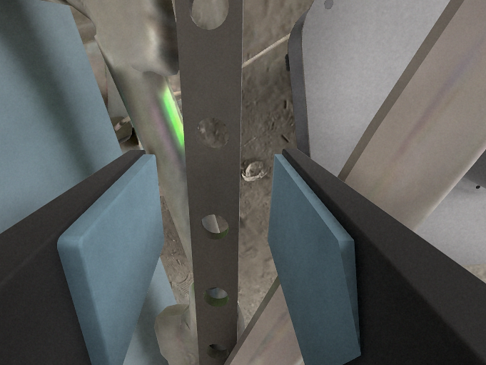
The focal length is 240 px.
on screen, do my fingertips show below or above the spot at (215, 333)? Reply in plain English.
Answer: In the camera image, the fingertips are above the spot at (215, 333).
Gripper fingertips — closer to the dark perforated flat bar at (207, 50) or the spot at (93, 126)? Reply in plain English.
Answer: It's the dark perforated flat bar.
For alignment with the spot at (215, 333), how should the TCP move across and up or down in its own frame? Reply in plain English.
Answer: You'd move 0.1 cm to the left and 7.9 cm down.
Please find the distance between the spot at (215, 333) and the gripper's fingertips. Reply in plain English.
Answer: 8.1 cm away.
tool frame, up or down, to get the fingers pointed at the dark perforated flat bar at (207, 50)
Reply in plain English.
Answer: Move up.
